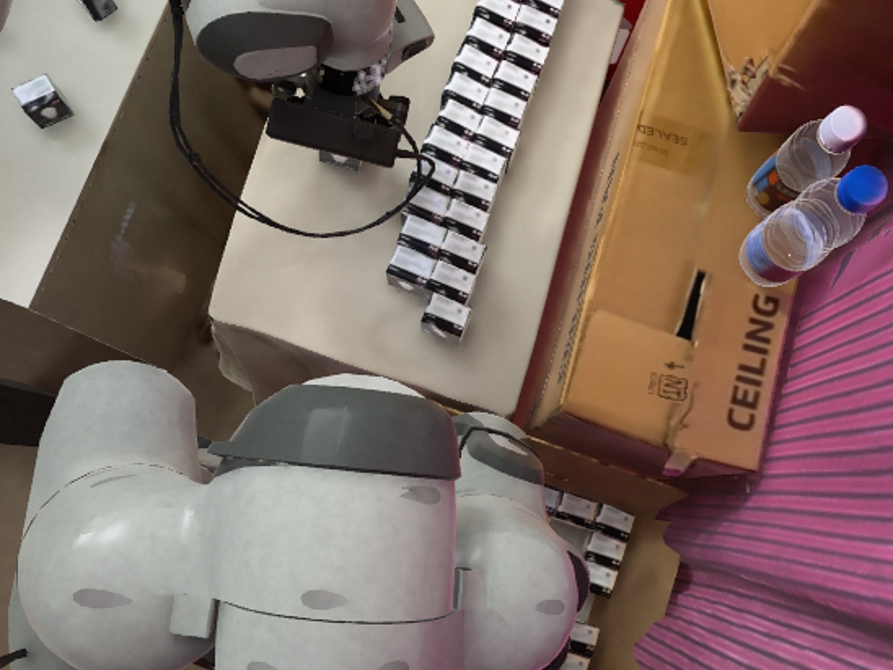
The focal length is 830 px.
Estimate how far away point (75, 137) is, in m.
1.197
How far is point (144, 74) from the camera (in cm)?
124.7
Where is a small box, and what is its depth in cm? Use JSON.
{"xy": [497, 12], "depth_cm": 102.8}
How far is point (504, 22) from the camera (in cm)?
102.8
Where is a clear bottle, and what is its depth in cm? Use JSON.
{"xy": [804, 225], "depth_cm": 65.1}
